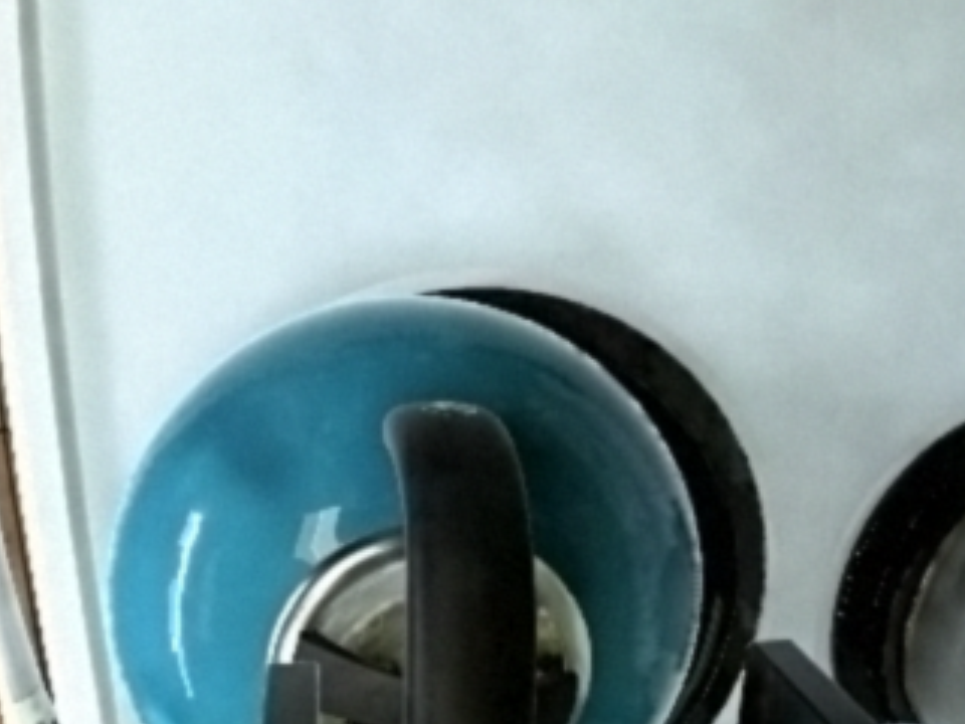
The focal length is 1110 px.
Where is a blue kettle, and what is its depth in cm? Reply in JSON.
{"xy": [345, 435], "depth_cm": 30.6}
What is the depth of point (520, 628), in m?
0.237
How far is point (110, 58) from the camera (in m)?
0.366
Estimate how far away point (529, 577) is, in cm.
24.1
